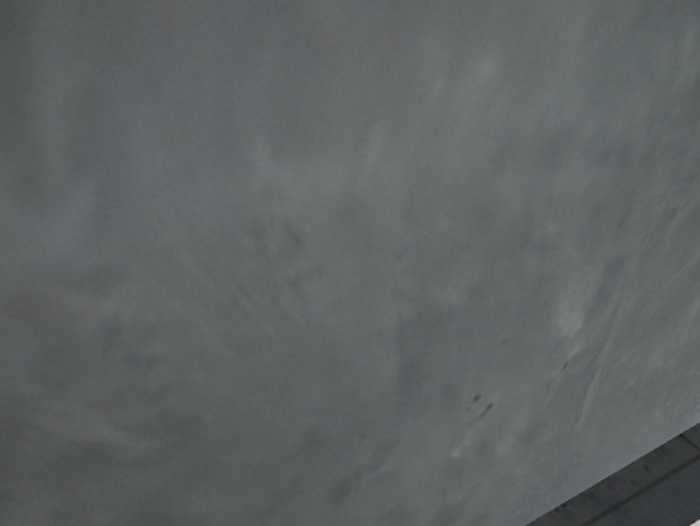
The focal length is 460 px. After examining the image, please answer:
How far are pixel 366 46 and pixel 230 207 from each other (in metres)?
0.050

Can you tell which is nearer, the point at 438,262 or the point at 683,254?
the point at 438,262

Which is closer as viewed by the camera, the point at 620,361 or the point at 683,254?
the point at 683,254

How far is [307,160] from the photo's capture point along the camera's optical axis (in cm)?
12.0

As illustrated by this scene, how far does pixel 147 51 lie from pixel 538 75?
10.7 centimetres

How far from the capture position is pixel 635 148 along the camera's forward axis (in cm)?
17.7

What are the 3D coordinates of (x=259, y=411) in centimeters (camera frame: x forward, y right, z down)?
(15.4, -3.2, 5.1)

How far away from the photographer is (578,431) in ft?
0.907

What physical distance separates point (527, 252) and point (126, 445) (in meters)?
0.153

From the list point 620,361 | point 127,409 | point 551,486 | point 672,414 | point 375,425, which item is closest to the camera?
point 127,409

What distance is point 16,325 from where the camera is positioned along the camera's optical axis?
10.4 centimetres

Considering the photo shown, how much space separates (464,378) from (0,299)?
0.167 metres

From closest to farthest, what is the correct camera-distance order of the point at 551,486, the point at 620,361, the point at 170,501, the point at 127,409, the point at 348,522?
the point at 127,409 < the point at 170,501 < the point at 348,522 < the point at 620,361 < the point at 551,486

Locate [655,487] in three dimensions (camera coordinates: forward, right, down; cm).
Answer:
(32.6, 20.5, 15.3)

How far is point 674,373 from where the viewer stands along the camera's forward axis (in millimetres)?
294

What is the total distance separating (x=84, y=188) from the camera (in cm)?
9.8

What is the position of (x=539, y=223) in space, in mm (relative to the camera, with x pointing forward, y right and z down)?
(173, 66, -13)

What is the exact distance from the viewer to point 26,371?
111 millimetres

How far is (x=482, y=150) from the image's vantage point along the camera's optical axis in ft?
0.476

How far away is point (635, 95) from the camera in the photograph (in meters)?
0.164

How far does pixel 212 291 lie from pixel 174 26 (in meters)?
0.064

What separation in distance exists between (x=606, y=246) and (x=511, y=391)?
0.076m

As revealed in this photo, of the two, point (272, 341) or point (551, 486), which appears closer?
point (272, 341)
